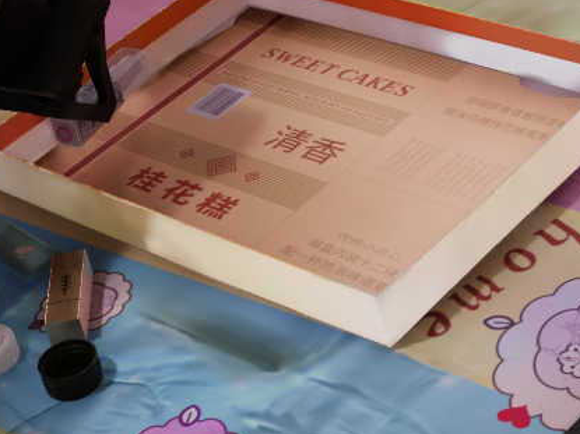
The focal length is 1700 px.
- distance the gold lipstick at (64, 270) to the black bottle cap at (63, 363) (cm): 6
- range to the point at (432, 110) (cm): 97
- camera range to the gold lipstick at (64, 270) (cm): 89
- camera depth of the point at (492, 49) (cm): 99
